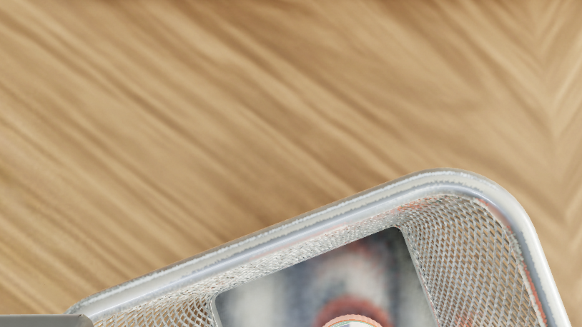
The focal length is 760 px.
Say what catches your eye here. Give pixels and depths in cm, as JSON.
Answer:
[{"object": "grey mesh pen holder", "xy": [369, 263], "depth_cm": 24.8}]

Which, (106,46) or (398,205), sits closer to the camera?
(398,205)

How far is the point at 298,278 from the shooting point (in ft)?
0.818

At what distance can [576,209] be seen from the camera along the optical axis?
0.245 metres

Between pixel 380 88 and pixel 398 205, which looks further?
pixel 380 88

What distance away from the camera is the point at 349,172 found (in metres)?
0.251

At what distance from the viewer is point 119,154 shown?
0.842ft

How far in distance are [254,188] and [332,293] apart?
0.142 ft

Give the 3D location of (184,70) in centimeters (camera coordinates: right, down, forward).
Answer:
(-3.5, -3.1, 25.5)

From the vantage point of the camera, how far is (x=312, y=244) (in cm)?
20.9

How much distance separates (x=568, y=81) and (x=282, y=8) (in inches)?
3.85

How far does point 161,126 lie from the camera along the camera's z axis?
0.839 feet

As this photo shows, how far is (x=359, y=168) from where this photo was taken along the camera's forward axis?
0.251 meters

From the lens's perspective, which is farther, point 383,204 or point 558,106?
point 558,106

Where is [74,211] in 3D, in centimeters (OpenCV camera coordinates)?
(-7.1, 1.6, 25.7)

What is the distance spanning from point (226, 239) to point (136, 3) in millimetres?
84

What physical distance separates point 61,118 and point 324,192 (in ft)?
0.297

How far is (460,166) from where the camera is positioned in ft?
0.814
